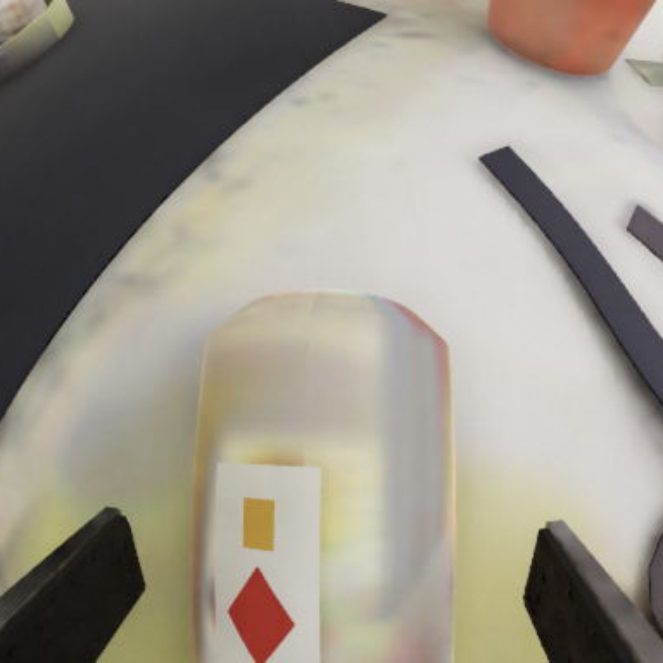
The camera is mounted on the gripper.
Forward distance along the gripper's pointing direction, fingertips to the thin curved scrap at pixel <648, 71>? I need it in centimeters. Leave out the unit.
15

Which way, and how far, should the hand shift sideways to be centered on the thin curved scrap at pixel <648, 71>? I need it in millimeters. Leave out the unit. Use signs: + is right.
189

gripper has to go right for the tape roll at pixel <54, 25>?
no

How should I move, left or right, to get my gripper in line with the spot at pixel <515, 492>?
right

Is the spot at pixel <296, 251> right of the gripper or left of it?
left

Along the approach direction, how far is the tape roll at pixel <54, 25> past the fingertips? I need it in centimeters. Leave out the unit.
18

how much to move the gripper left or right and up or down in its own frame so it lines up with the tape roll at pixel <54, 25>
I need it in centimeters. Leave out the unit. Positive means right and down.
(-25, -28)

